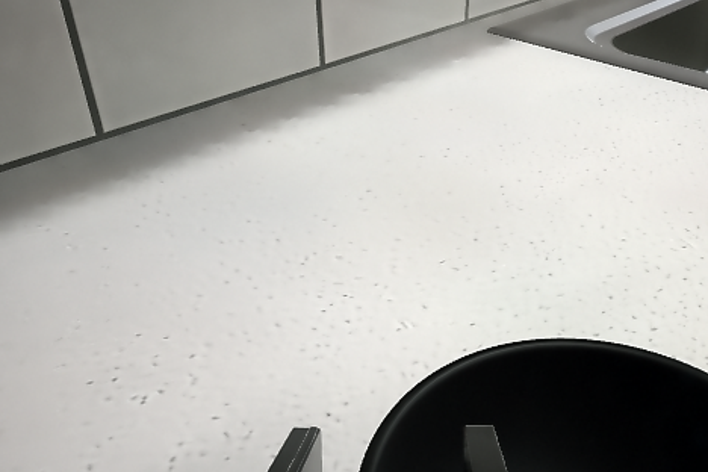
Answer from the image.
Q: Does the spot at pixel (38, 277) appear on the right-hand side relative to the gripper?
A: no
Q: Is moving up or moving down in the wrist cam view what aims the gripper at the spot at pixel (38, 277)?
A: up
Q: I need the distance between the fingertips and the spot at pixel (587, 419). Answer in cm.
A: 7.7 centimetres
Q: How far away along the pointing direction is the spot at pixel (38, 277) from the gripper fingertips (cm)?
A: 17.3 centimetres
